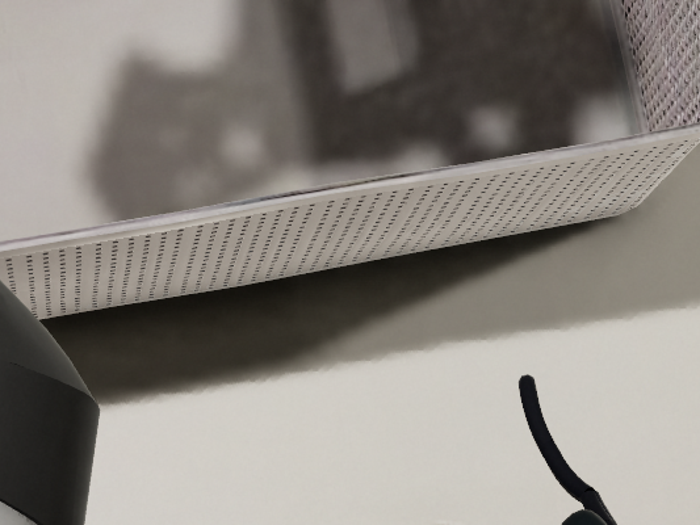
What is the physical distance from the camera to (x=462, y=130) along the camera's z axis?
1.029 m

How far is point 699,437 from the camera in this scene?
1.008 m

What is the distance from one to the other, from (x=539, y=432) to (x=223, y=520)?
0.605ft

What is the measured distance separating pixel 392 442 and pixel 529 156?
0.147 metres

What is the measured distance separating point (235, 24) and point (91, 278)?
13.9 cm

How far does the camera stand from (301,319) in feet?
3.304

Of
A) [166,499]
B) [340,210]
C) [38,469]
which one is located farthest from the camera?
[166,499]

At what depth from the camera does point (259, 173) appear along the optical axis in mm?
1017

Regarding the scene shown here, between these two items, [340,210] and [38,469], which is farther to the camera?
[340,210]

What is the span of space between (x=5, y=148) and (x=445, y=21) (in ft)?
0.566

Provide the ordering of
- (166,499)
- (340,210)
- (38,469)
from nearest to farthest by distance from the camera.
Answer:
(38,469), (340,210), (166,499)

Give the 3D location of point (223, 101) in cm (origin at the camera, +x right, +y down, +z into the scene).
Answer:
(-4.7, -6.0, 102.3)

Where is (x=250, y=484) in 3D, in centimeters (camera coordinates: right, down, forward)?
(-3.6, 8.0, 98.8)

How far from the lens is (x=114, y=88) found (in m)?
1.021

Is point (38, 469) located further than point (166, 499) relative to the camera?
No

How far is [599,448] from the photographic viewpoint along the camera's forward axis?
3.293ft

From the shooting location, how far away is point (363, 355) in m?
1.005

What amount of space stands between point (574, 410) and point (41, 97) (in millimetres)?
228

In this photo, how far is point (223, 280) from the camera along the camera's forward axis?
990mm

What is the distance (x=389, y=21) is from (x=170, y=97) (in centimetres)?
8.8

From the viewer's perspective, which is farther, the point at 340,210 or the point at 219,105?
the point at 219,105

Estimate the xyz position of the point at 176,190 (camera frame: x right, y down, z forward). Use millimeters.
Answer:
(-64, -26, 1012)

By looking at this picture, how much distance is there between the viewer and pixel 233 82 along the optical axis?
3.366 feet
